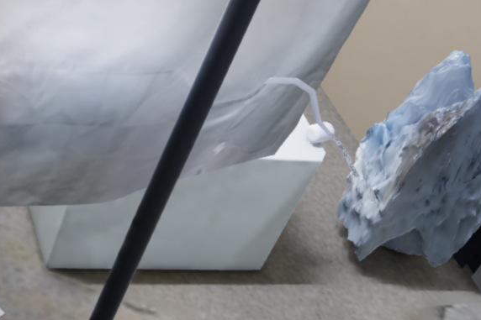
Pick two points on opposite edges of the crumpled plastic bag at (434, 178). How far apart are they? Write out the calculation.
Actual size ≈ 29.3 cm
Edge pixels: (380, 122), (480, 226)
Size in pixels = √((480 - 380)² + (226 - 122)²) = 144 px
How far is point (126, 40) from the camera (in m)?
0.78
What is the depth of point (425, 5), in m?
2.18
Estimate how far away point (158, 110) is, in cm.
85.1
